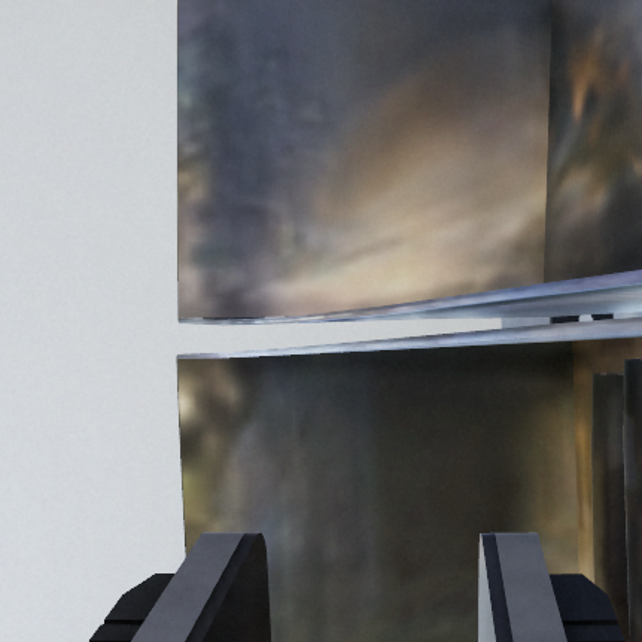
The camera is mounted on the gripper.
measured depth of the spot at pixel x=618, y=90 = 27.6 cm
left/right shift for the spot at pixel x=618, y=90 = right: 6.1 cm
Tool tip up/down in camera frame to the spot at pixel x=618, y=90 = up
